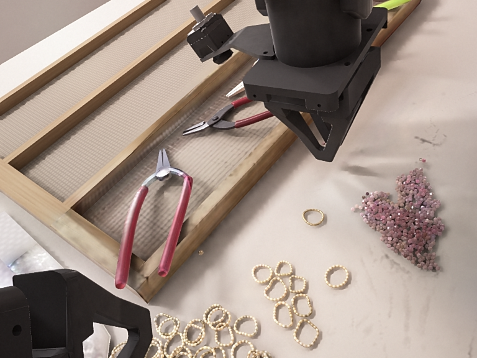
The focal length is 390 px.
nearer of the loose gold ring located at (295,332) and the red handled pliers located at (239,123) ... The loose gold ring
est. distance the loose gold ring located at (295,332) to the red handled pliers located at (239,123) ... 20 cm
